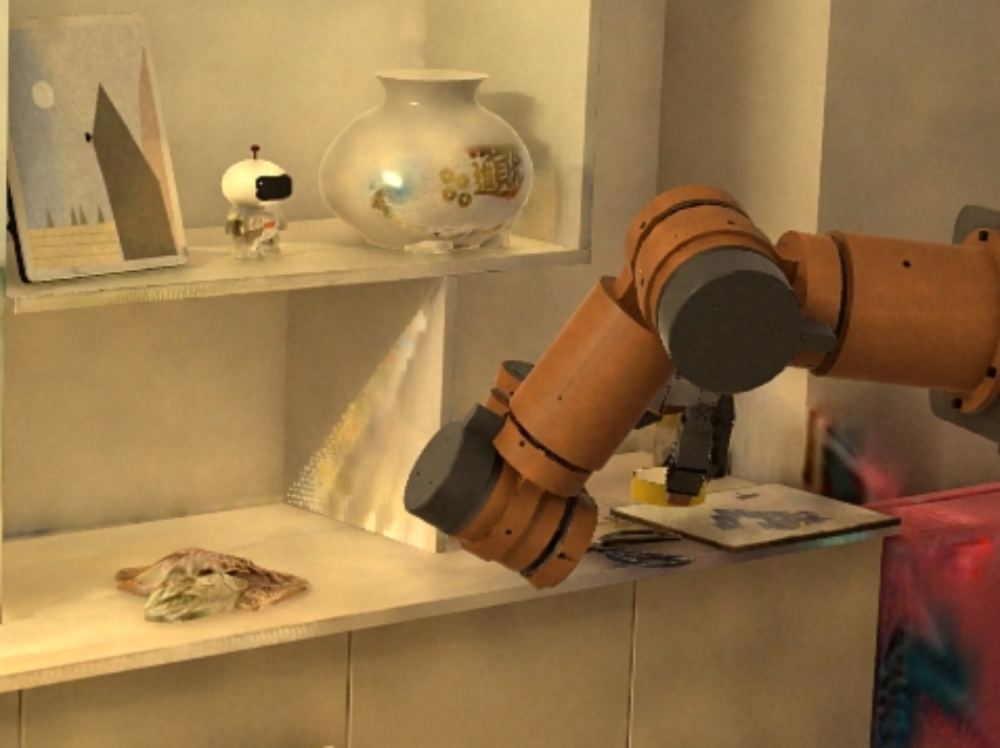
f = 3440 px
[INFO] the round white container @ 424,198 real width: 0.7 feet
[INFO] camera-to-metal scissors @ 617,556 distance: 11.9 feet
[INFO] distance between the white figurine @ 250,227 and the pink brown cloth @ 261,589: 1.2 feet
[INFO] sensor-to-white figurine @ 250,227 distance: 11.4 feet
